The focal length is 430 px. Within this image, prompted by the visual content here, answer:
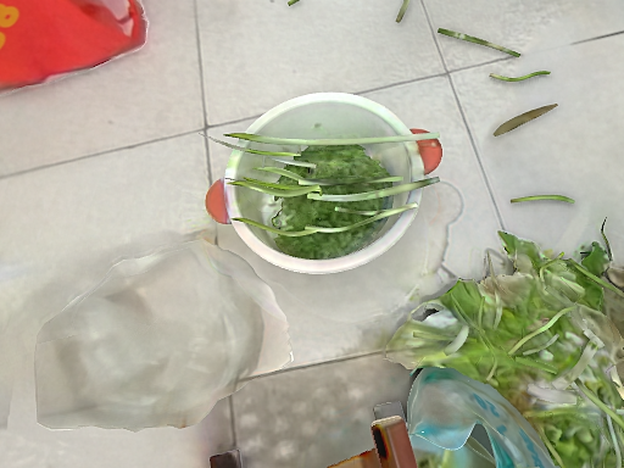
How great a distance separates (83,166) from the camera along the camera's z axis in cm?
73.7

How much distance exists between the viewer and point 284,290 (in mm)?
609

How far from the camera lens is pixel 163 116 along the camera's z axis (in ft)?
2.46

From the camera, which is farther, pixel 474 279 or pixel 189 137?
pixel 189 137

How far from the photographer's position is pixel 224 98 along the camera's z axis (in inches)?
29.31

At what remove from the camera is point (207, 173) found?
2.282 feet

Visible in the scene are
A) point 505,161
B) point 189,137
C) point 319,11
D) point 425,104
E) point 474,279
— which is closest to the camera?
point 474,279

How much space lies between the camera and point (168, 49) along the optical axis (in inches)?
31.64

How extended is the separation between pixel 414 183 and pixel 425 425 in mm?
265

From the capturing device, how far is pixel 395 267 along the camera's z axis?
0.60 meters

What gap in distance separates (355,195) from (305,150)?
143mm

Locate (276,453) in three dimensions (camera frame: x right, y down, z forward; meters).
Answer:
(-0.044, 0.272, 0.537)

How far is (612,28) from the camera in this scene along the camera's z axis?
0.68 m

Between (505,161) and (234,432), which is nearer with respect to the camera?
(234,432)

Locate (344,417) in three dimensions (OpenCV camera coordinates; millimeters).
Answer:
(40, 228, 540)

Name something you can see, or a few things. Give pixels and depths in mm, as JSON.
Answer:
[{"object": "green onion", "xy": [385, 140], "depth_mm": 553}, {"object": "translucent plastic bag", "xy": [165, 302], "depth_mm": 559}]

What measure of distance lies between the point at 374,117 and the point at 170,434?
1.623 ft

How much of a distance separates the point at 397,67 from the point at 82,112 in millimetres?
560
